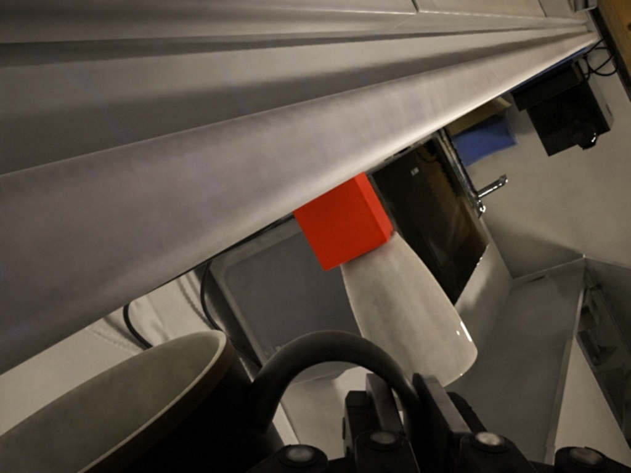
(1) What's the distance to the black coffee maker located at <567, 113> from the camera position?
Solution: 154 cm from the camera.
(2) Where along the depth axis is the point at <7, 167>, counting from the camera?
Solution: That's 11 cm.
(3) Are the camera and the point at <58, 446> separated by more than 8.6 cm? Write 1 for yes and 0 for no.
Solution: 1
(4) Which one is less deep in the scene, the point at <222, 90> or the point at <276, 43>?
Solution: Should be the point at <222, 90>.
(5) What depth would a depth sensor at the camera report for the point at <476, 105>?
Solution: Close to 33 cm.
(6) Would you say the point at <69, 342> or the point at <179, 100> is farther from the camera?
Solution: That would be the point at <69, 342>.
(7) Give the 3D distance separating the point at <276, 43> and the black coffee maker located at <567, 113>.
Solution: Just about 154 cm.
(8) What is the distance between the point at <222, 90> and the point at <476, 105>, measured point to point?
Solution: About 21 cm apart.
